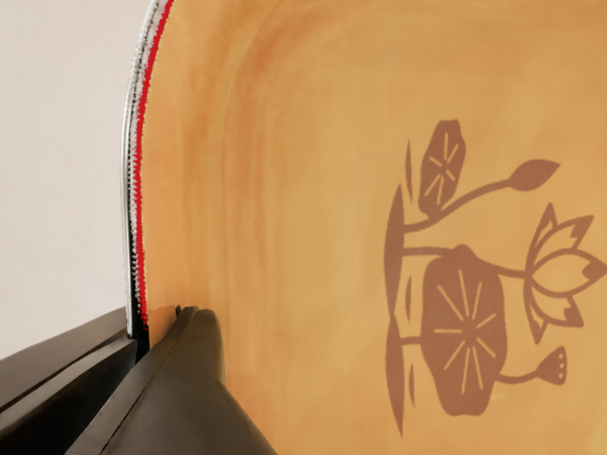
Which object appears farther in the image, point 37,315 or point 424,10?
point 37,315

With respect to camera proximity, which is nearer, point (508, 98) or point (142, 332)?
point (142, 332)

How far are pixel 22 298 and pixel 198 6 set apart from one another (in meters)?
0.50

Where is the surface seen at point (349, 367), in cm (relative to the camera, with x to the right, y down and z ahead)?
(0.8, 2.4, 13.4)

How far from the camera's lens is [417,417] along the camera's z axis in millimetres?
141

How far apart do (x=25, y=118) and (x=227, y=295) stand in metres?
0.45

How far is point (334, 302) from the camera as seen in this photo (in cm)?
13.0

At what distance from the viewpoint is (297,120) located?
0.12m

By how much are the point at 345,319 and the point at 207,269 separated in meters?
0.03

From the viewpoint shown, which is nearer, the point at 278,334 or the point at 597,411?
the point at 278,334

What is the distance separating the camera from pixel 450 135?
133 millimetres

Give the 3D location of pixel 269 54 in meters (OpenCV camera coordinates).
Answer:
(-0.005, -0.025, 0.117)

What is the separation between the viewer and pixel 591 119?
14.4 cm

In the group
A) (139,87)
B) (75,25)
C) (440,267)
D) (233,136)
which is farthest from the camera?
(75,25)

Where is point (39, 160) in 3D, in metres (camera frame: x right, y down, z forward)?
(-0.176, -0.045, 0.535)

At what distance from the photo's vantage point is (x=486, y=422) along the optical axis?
0.15 m

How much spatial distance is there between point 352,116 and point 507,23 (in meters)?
0.03

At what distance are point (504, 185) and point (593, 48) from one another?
3.0 centimetres

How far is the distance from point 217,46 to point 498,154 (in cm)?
5.6

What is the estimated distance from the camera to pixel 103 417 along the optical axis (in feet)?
0.19

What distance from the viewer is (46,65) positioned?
52.5cm

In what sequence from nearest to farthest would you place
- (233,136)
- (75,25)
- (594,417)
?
1. (233,136)
2. (594,417)
3. (75,25)

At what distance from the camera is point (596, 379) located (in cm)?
15.6
